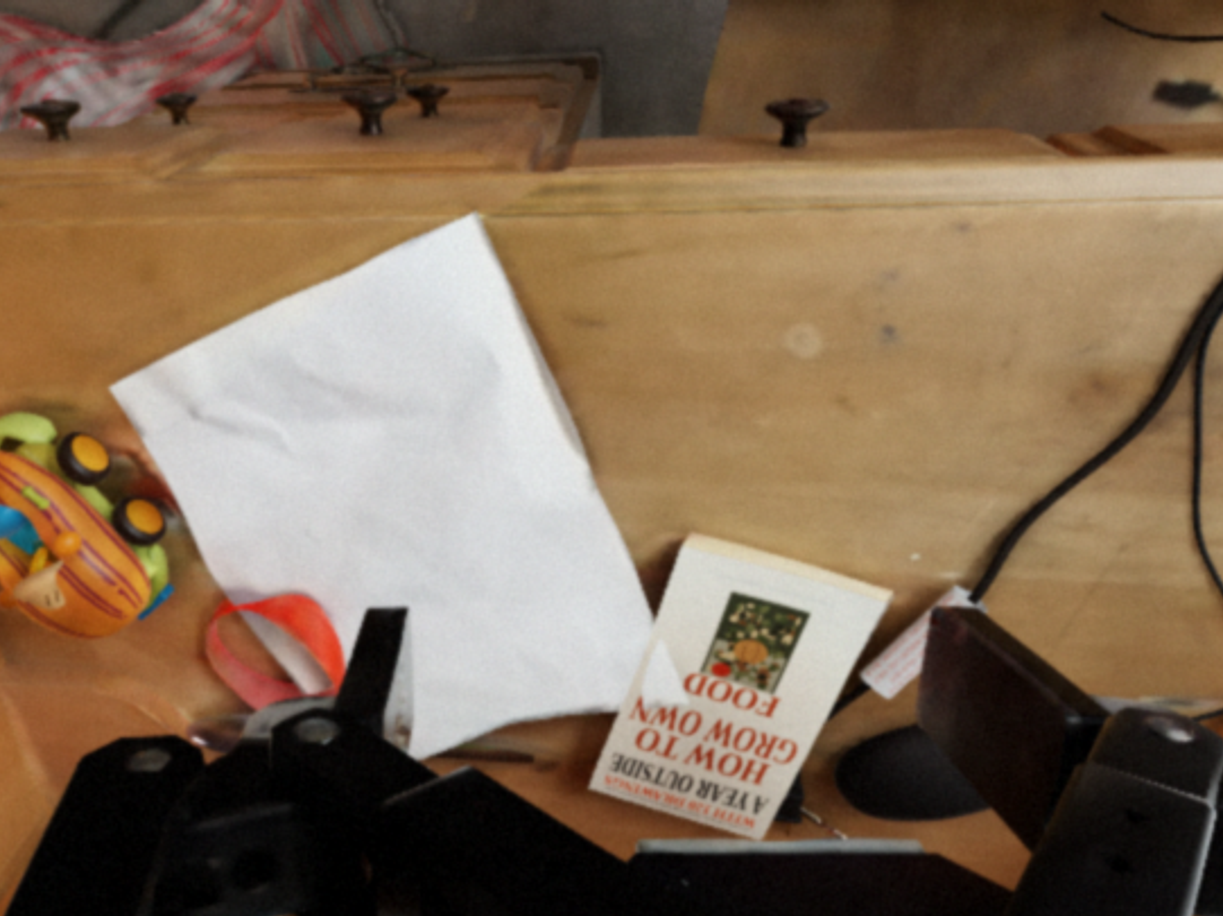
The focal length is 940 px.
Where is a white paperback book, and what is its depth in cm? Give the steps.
Location: (772, 686)
Edges: (644, 652), (825, 722)
Size in pixels = √((825 − 644)² + (722 − 652)²) = 194 px
Real size ≈ 10.5 cm
Depth = focal length × real size / size in pixels = 940 × 10.5 / 194 = 50.9 cm
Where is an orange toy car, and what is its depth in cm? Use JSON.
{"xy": [116, 580], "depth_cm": 48.9}
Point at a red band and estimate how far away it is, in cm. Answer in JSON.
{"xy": [306, 627], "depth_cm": 52.4}
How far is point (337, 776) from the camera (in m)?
0.102
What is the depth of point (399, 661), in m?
0.136
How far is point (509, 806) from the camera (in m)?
0.090
